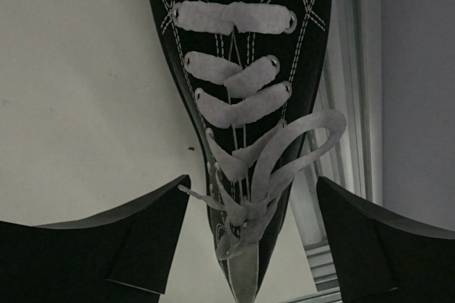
[request] how far is the hand from point (377, 50) at the finger tips
Answer in a sentence.
[reply] I'd put it at 14.3 centimeters.
